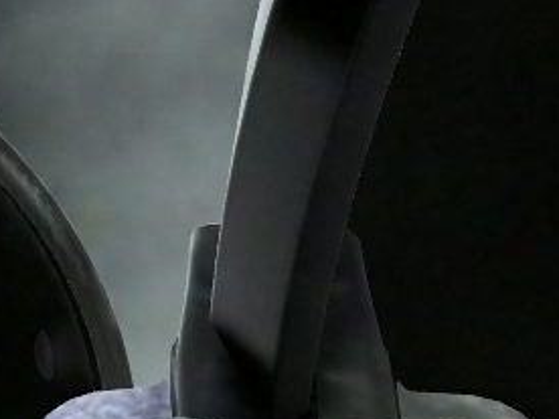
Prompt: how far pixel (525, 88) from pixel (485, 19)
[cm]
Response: 1.1 cm

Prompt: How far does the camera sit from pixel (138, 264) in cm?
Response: 40.2 cm

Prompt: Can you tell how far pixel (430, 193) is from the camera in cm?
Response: 16.4 cm

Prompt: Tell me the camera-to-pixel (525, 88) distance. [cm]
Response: 16.1 cm

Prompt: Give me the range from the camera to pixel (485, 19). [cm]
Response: 15.5 cm

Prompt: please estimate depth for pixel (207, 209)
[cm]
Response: 40.2 cm

